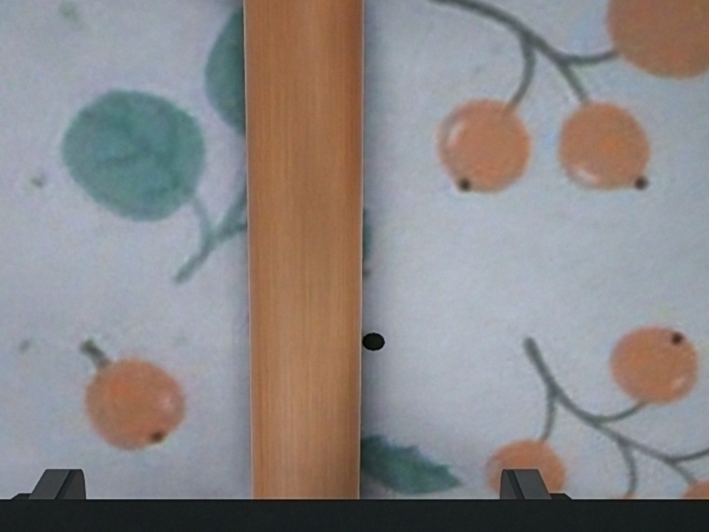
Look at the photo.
range to the rolling pin @ (296,108) ... 19.7 centimetres
range to pixel (261,197) ... 20.6 centimetres
range to pixel (144,485) ... 24.7 centimetres
range to pixel (708,160) ... 22.9 centimetres
